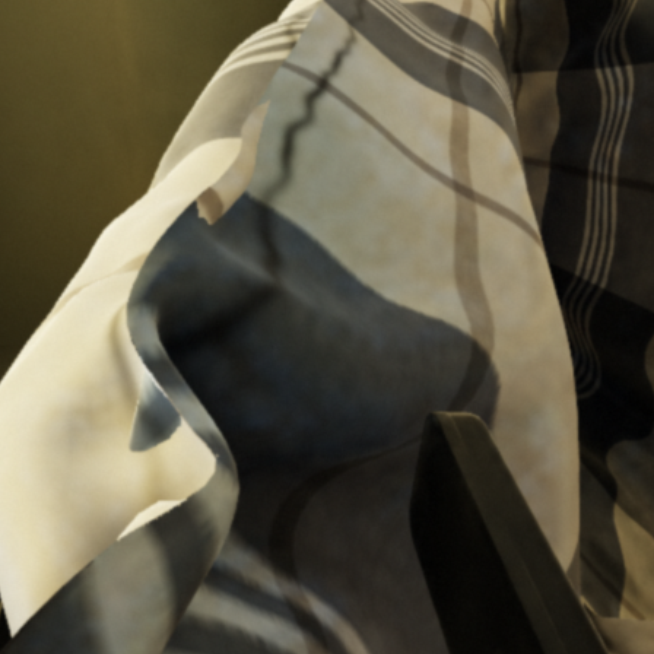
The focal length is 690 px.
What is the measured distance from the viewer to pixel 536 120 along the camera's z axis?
618 millimetres

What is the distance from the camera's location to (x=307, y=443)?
93 millimetres

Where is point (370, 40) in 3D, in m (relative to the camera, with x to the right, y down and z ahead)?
(0.014, -0.102, 0.238)

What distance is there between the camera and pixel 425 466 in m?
0.097

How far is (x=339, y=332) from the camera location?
0.096 m

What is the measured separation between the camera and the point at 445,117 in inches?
8.98

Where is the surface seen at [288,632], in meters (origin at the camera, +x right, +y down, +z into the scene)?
(-0.006, 0.035, 0.088)

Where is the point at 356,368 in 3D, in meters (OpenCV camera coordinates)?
(0.003, 0.005, 0.096)

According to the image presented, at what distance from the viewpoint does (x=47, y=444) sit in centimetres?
7.1

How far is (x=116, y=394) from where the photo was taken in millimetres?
77

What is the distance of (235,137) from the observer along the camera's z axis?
6.46 inches

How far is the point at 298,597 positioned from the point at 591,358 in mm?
506

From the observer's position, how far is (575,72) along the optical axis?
54.1cm

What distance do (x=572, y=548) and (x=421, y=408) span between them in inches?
3.34
